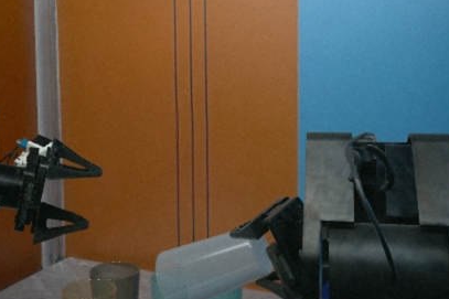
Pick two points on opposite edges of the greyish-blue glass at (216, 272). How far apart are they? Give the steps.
Real size ≈ 7.3 cm
Opposite edges: (205, 239), (223, 294)
Size in the image = √((223 − 205)² + (294 − 239)²) = 58 px
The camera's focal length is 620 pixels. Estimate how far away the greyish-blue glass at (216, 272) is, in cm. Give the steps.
Depth = focal length × real size / size in the image = 620 × 7.3 / 58 = 78.0 cm
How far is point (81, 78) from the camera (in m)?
1.486
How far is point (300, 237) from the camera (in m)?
0.699
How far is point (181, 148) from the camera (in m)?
1.384
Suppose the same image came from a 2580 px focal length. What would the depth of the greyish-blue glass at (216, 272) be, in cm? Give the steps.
Depth = focal length × real size / size in the image = 2580 × 7.3 / 58 = 324.7 cm
